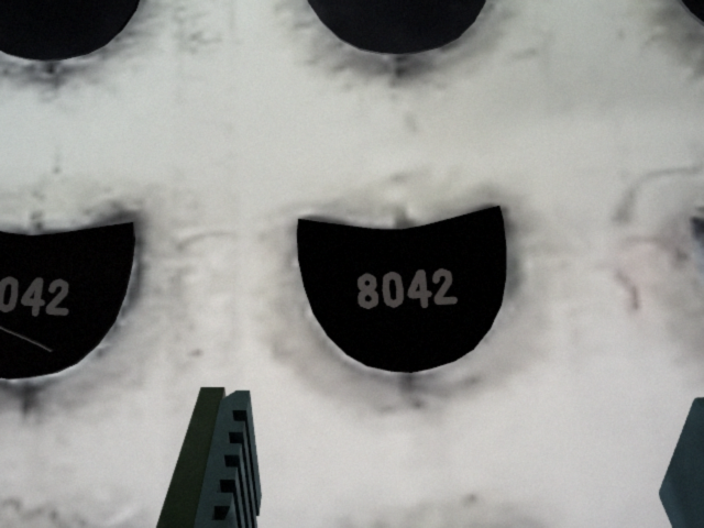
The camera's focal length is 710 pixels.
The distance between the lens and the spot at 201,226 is 18.4cm.
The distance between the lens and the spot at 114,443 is 17.3cm.
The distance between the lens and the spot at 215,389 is 10.4cm.
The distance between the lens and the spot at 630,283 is 18.1cm.
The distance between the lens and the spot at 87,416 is 17.4cm.
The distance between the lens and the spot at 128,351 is 17.8cm.
